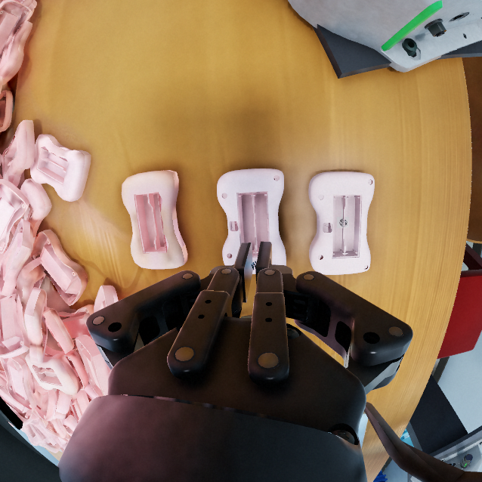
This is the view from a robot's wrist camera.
claw alignment to the pink plastic case at x=338, y=259:
63 millimetres right, then 18 millimetres down
the pink plastic case at x=338, y=259 forward distance from tips along the approach axis:
31 millimetres
